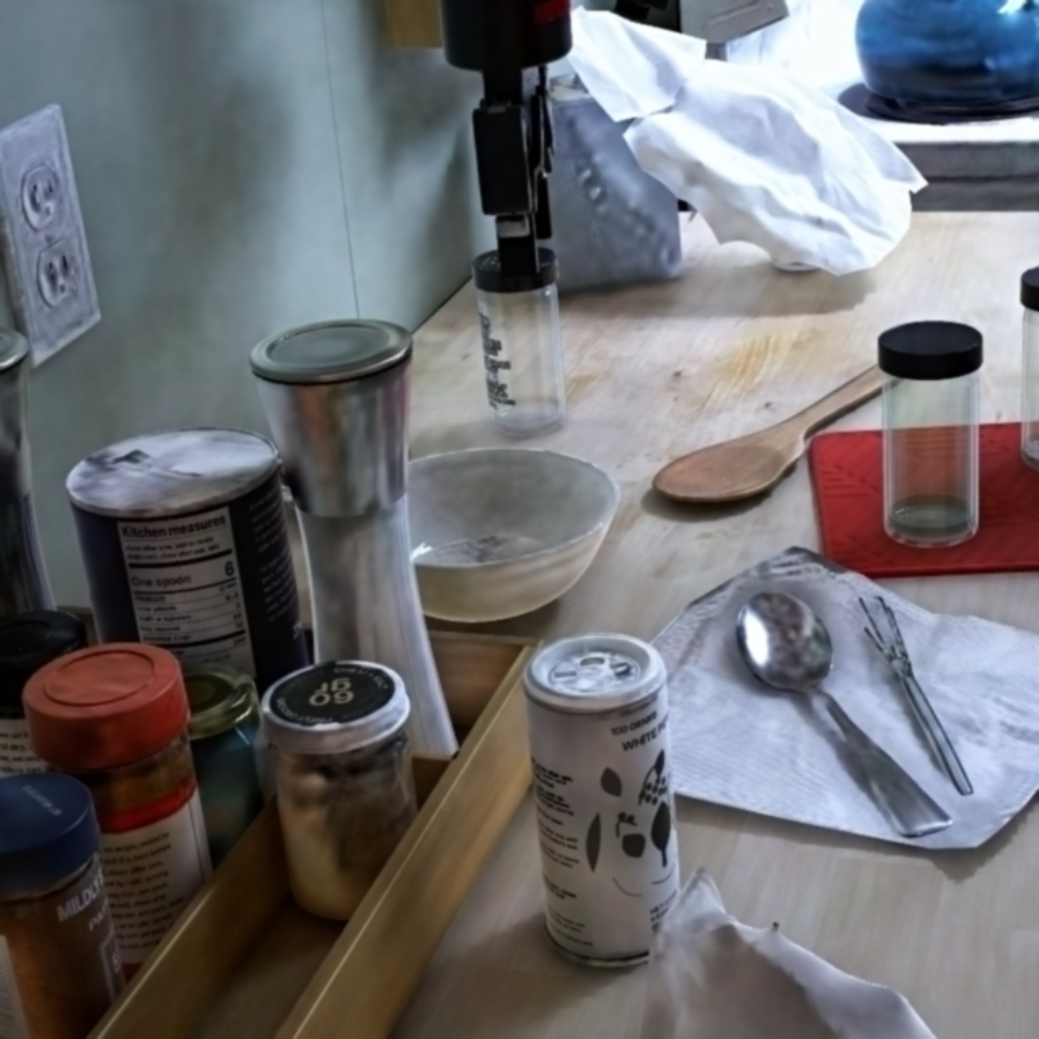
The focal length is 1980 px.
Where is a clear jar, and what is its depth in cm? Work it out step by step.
Position in the image: (916, 480)
Endpoints: (883, 458), (978, 458)
Apparent size = 978 - 883 = 95 px
Actual size ≈ 4.7 cm
Depth = focal length × actual size / apparent size = 1980 × 4.7 / 95 = 98.0 cm
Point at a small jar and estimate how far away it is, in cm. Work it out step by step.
Position in the image: (349, 705)
Endpoints: (277, 802), (413, 776)
Apparent size = √((413 - 277)² + (802 - 776)²) = 138 px
Actual size ≈ 5.1 cm
Depth = focal length × actual size / apparent size = 1980 × 5.1 / 138 = 73.2 cm
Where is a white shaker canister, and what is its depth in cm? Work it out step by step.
Position in the image: (574, 735)
Endpoints: (591, 633), (612, 965)
Apparent size = √((612 - 591)² + (965 - 633)²) = 333 px
Actual size ≈ 12.1 cm
Depth = focal length × actual size / apparent size = 1980 × 12.1 / 333 = 71.9 cm
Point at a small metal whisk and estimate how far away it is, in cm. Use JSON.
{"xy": [898, 664], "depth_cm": 88.4}
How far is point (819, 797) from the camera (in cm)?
80.2
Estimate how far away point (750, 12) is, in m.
1.745
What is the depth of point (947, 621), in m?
0.926
